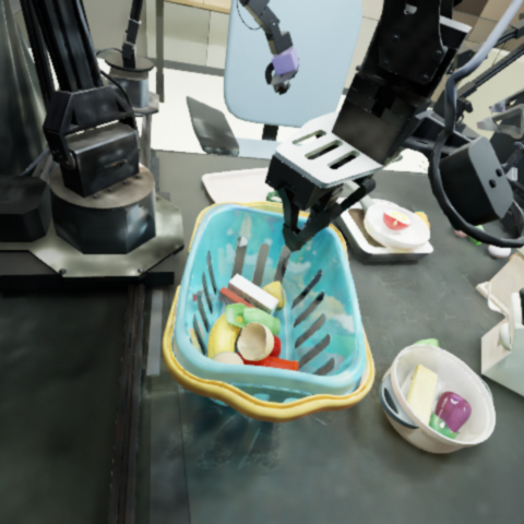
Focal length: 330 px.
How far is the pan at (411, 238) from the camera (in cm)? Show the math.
Actual span ≈ 11.8 cm
Opposite edges: (364, 215), (427, 240)
Span in the image = sqrt((427 - 364)^2 + (240 - 215)^2) = 68 px
Distance = focal length * actual span / span in the image = 330 * 11.8 / 68 = 57.3 cm
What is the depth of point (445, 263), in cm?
65.1
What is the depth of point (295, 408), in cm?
25.6
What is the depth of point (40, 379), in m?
0.357
